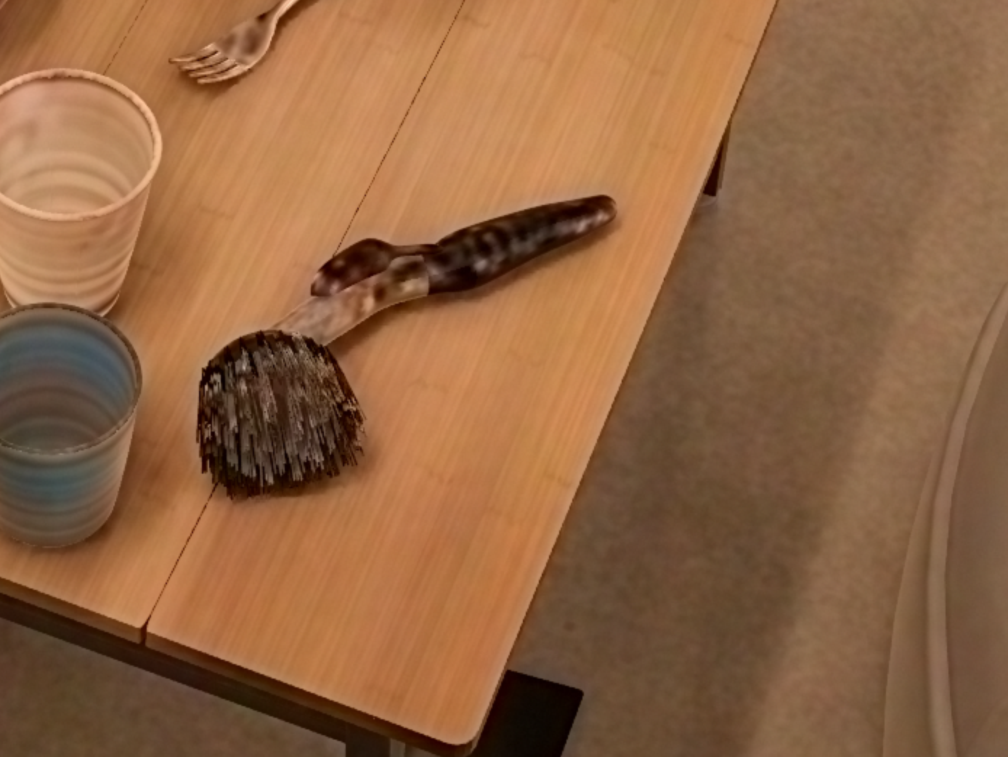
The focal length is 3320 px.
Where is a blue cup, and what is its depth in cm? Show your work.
Position in the image: (26, 445)
Opposite edges: (15, 538), (63, 303)
Apparent size = sqrt((63 - 15)^2 + (538 - 303)^2) = 240 px
Physical size: about 10.9 cm
Distance = focal length * physical size / apparent size = 3320 * 10.9 / 240 = 150.8 cm
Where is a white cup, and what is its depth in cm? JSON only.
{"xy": [44, 132], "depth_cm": 155.4}
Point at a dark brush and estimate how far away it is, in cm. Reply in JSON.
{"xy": [254, 385], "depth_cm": 148.2}
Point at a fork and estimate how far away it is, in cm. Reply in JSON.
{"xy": [237, 44], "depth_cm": 168.3}
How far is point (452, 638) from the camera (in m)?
1.481
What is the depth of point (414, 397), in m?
1.560
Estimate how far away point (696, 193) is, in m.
1.643
